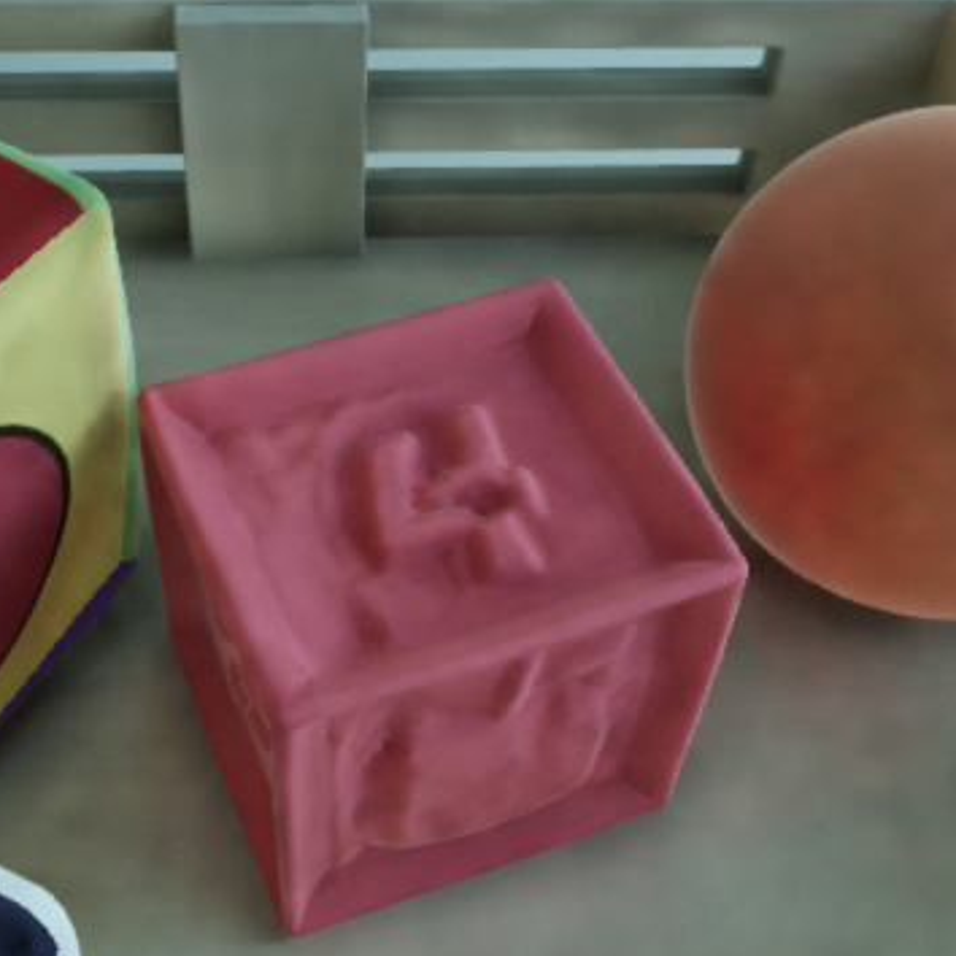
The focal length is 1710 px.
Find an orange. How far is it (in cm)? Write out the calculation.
Pixel: (941, 438)
Opposite edges: (951, 105), (951, 618)
Size in pixels = 618 - 105 = 513 px
True size ~ 6.8 cm
Distance from the camera = focal length * true size / size in pixels = 1710 * 6.8 / 513 = 22.7 cm
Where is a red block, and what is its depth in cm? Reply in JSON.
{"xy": [414, 633], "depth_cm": 19.7}
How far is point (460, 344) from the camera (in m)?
0.223
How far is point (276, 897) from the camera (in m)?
0.228
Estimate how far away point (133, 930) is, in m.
0.227
